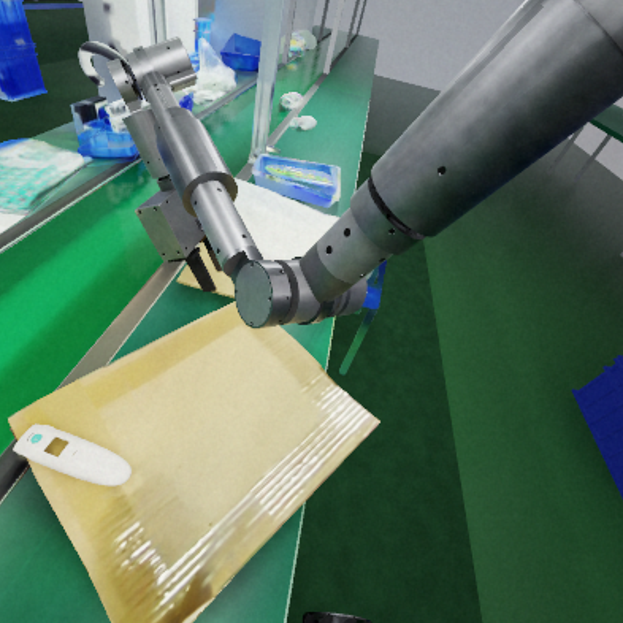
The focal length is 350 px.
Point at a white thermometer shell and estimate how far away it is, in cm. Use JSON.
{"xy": [87, 465], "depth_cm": 39.4}
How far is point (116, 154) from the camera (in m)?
1.02
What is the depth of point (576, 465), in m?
1.48
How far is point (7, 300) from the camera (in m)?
0.62
